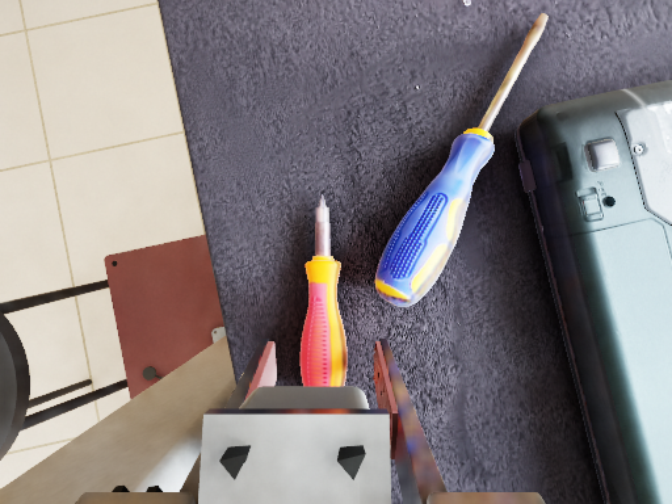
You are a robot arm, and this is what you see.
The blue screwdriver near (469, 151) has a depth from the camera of 15 cm.
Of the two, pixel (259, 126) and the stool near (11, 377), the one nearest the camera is pixel (259, 126).
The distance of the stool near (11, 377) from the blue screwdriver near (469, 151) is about 69 cm.
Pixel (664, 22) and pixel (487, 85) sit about 12 cm from each other.
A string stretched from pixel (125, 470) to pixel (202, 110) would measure 23 cm.
